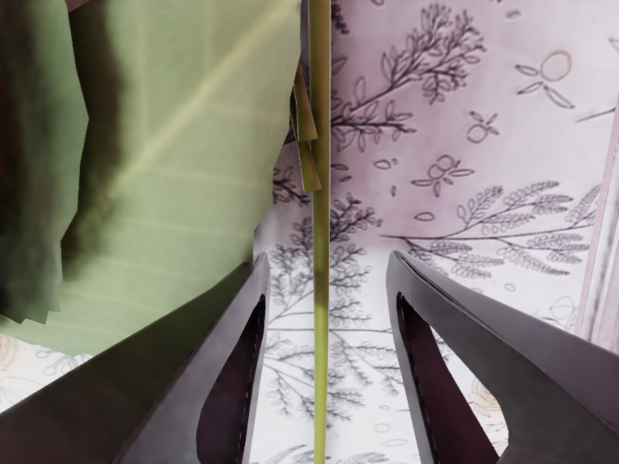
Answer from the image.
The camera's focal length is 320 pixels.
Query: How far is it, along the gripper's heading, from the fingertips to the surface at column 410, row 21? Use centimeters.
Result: 2.9 cm.
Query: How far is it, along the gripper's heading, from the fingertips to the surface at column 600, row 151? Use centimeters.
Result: 2.1 cm.
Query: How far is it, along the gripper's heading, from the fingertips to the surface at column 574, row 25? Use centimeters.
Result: 2.9 cm.
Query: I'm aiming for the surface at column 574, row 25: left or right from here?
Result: Going by the photo, right.
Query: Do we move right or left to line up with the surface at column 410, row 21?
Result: Right, judging by the image.
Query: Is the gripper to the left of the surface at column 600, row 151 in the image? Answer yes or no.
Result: Yes
